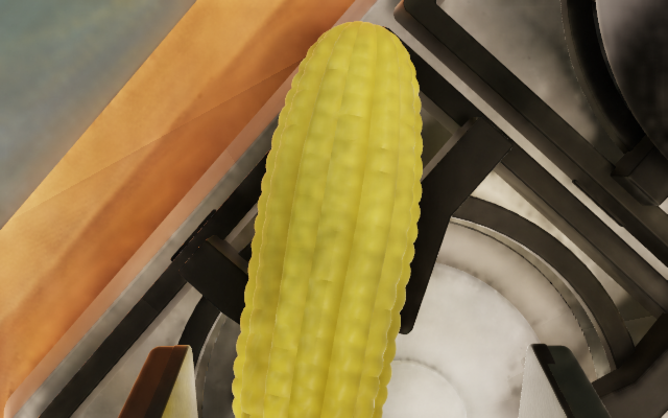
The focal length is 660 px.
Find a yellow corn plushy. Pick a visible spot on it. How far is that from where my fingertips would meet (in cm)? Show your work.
Where the fingertips would meet: pixel (357, 378), depth ≈ 13.1 cm
Yellow corn plushy: pixel (353, 229), depth ≈ 12.3 cm
Ahead = object depth - fingertip depth = 12.3 - 13.1 = -0.8 cm
Right of the fingertips ≈ -0.1 cm
Down from the fingertips ≈ -3.0 cm
Straight-line distance = sqrt(ahead^2 + right^2 + down^2) = sqrt((-0.8)^2 + (-0.1)^2 + (-3.0)^2) = 3.1 cm
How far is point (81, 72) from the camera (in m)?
0.101
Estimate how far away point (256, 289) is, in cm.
12.7
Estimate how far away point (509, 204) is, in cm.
16.7
